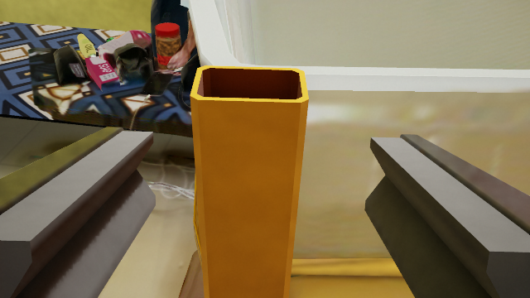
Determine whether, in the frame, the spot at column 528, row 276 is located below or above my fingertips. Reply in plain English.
In the frame, the spot at column 528, row 276 is below the fingertips.
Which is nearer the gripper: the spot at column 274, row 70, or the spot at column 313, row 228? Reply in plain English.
The spot at column 274, row 70 — that one's closer.
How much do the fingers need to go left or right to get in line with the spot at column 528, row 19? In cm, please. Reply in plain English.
Around 22.1 cm to the right.
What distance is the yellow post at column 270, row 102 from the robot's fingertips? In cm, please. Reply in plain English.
About 2.0 cm from the yellow post.
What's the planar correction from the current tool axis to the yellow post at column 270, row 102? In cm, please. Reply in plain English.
It's 0.2 cm to the right and 1.5 cm up in the gripper's frame.
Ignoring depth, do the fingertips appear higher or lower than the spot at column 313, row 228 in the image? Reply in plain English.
The fingertips are higher in the image.
